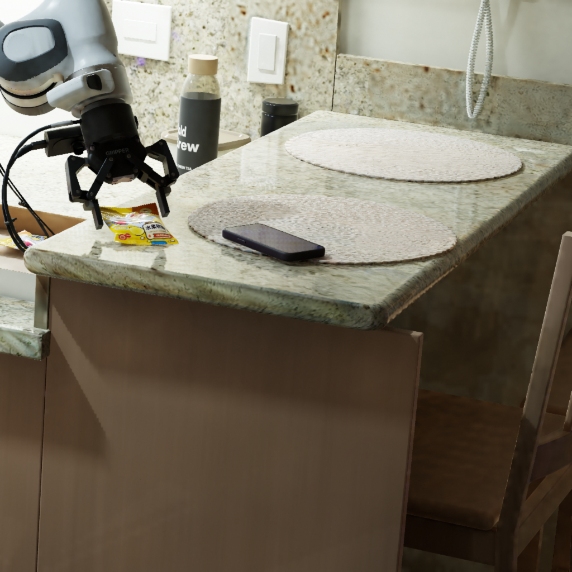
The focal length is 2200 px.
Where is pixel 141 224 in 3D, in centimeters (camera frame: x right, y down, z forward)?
(-19.7, -8.3, 299.4)

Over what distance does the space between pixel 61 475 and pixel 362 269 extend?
501 millimetres

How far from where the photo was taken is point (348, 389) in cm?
282.6

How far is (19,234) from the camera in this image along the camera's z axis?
3.374 meters

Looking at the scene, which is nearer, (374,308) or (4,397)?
(374,308)

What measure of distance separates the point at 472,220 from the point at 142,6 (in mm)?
1052

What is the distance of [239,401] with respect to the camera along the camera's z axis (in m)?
2.884

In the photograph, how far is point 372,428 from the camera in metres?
2.827

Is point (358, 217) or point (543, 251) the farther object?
point (543, 251)

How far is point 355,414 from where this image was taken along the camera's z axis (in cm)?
283.1

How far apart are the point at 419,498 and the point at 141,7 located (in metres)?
1.404

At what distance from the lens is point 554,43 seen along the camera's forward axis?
3822 mm

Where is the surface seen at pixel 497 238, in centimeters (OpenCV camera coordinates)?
(37.9, -8.5, 393.9)

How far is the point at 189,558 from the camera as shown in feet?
9.723

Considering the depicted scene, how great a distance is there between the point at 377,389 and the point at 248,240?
299 millimetres

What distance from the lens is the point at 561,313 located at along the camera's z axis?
2.842m

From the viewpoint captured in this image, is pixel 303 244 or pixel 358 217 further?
pixel 358 217
